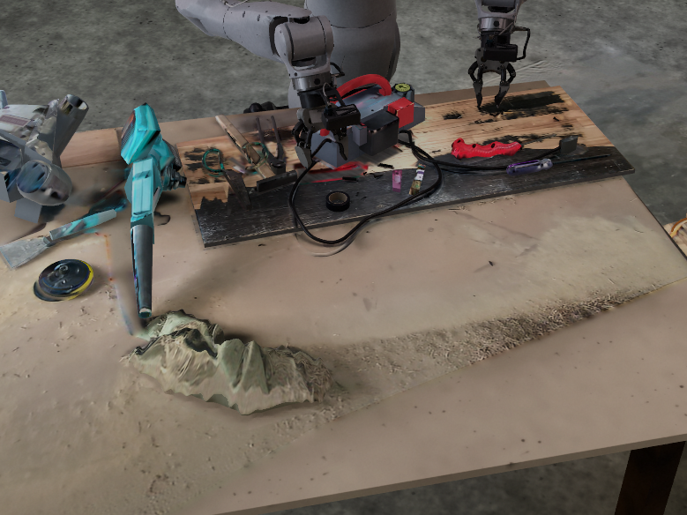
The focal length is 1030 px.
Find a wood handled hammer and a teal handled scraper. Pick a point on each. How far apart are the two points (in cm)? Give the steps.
Wood handled hammer: pixel (273, 182), depth ≈ 209.3 cm
Teal handled scraper: pixel (26, 251), depth ≈ 195.5 cm
Offset across the image ≈ 47.8 cm
Depth offset = 209.3 - 195.5 = 13.8 cm
Total distance = √(offset across the image² + depth offset²) = √(47.8² + 13.8²) = 49.8 cm
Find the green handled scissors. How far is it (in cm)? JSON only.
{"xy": [236, 177], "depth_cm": 210.5}
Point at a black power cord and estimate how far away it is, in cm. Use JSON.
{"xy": [306, 231], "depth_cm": 195.4}
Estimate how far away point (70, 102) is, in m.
2.047
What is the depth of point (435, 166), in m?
2.157
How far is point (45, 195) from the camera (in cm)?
195.3
